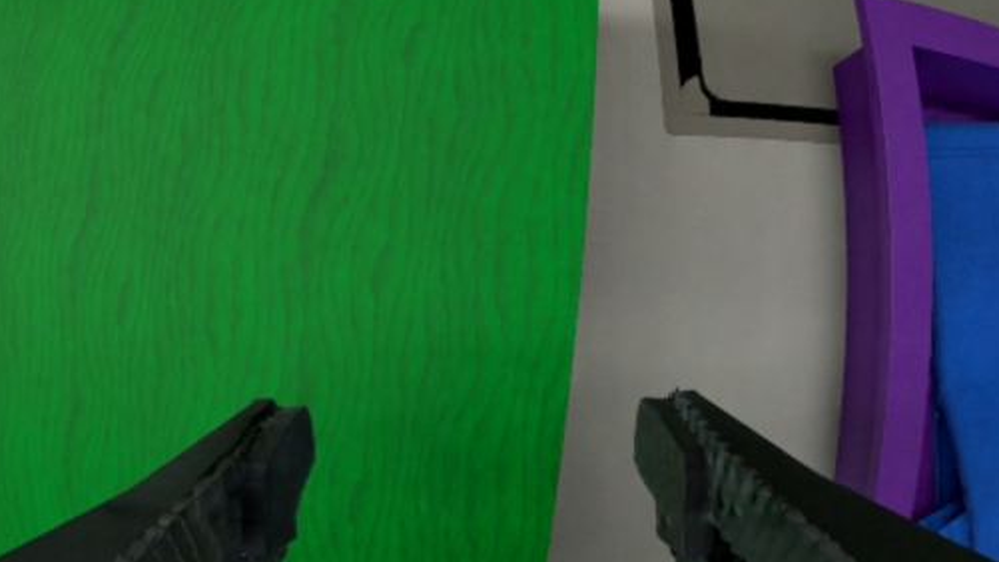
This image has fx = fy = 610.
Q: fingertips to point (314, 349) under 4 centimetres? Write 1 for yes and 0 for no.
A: 0
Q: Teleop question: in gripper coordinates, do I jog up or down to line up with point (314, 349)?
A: down
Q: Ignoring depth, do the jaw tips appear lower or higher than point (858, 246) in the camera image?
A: lower
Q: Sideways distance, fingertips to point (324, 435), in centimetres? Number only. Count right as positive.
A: -4.0
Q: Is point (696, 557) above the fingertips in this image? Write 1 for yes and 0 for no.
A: 0
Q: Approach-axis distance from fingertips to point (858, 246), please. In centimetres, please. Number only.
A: 14.1
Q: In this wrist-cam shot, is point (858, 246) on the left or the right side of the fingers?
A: right
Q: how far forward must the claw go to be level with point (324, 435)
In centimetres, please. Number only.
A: 4.5
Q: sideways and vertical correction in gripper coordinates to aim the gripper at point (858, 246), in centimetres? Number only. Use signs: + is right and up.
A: [17.8, -3.4]
